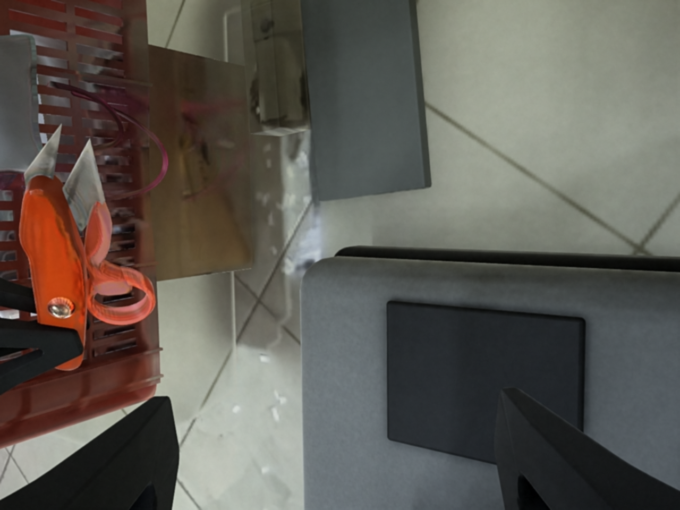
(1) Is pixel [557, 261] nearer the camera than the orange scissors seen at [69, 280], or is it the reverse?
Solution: The orange scissors seen at [69, 280].
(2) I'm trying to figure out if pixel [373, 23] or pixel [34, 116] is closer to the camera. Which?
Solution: Pixel [34, 116].
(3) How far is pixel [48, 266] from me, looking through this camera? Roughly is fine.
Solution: Roughly 10 inches.
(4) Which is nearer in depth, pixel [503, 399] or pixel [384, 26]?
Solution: Pixel [503, 399].
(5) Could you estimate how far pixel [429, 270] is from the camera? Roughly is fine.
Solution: Roughly 26 inches.
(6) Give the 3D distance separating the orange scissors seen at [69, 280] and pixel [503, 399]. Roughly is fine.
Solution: Roughly 8 inches.
